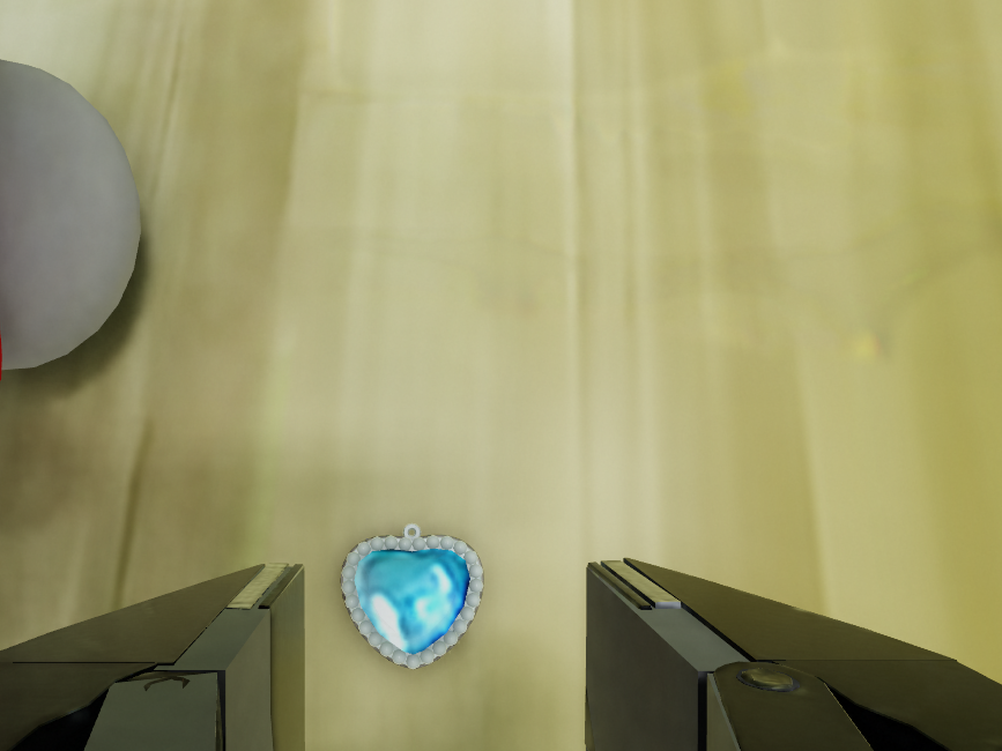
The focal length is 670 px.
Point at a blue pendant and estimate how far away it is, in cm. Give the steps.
Pixel: (399, 614)
Opposite edges: (364, 539), (462, 637)
Size in pixels = sqrt((462 - 364)^2 + (637 - 539)^2) = 139 px
Actual size: about 3.2 cm
Distance from the camera = focal length * actual size / size in pixels = 670 * 3.2 / 139 = 15.4 cm
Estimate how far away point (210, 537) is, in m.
0.16
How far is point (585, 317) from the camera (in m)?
0.18
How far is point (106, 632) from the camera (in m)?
0.07
